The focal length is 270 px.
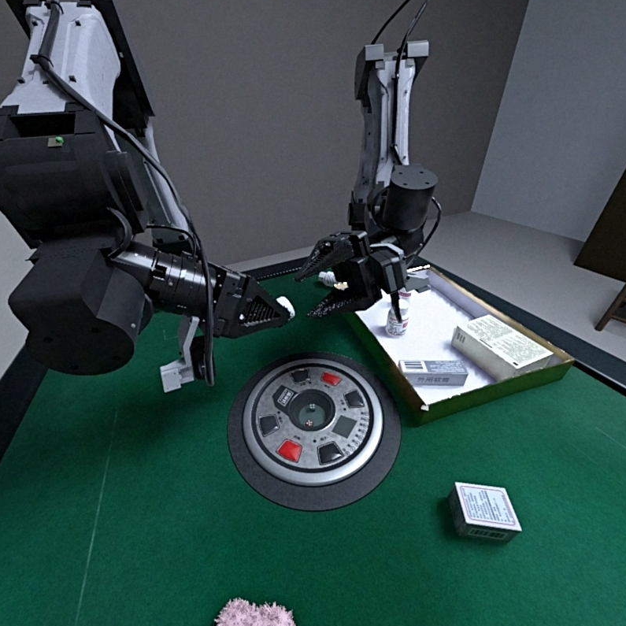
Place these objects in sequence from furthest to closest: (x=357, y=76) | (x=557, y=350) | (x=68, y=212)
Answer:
(x=357, y=76), (x=557, y=350), (x=68, y=212)

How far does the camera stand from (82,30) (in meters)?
0.23

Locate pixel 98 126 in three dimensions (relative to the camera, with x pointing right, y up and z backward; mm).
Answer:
(-151, 131, -180)

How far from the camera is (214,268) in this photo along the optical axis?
284 millimetres

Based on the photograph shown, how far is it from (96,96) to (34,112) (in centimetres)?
6.1

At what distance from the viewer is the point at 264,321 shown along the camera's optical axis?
1.009 ft

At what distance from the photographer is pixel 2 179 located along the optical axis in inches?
6.15

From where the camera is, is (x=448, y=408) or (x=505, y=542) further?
(x=448, y=408)

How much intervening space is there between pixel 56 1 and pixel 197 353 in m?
0.34

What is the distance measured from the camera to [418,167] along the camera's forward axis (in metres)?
0.36

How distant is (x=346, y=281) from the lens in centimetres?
41.9

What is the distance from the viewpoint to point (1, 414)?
0.38 m

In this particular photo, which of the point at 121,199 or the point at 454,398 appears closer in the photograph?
the point at 121,199

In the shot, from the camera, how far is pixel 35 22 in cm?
21.9

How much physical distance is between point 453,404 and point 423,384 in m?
0.06

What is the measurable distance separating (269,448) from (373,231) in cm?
35.5

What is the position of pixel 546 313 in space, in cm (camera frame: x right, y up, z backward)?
(141.4, 0.2, -173.3)
